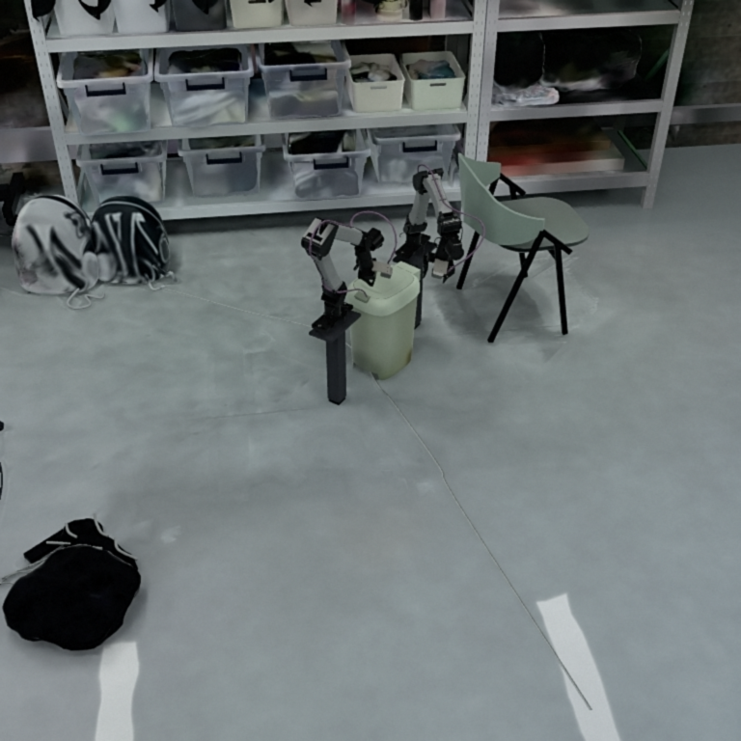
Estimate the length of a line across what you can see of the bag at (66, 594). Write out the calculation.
Real span ≈ 44.4 cm
Opposite edges: (21, 638), (119, 545)
Apparent span = √((119 - 21)² + (638 - 545)²) = 135 px
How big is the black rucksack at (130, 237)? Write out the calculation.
Real span ≈ 41.6 cm
Opposite edges: (124, 195), (138, 283)
Apparent span = √((138 - 124)² + (283 - 195)²) = 89 px
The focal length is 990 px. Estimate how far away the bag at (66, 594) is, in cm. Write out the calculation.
Depth = focal length × real span / apparent span = 990 × 44.4 / 135 = 325.6 cm
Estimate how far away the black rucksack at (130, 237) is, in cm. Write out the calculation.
Depth = focal length × real span / apparent span = 990 × 41.6 / 89 = 462.7 cm
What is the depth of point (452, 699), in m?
2.932
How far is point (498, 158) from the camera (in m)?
5.148
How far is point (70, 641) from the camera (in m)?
3.000
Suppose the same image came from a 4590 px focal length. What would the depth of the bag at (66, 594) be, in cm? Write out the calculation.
Depth = focal length × real span / apparent span = 4590 × 44.4 / 135 = 1509.6 cm
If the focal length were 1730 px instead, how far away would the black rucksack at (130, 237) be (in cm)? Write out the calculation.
Depth = focal length × real span / apparent span = 1730 × 41.6 / 89 = 808.6 cm
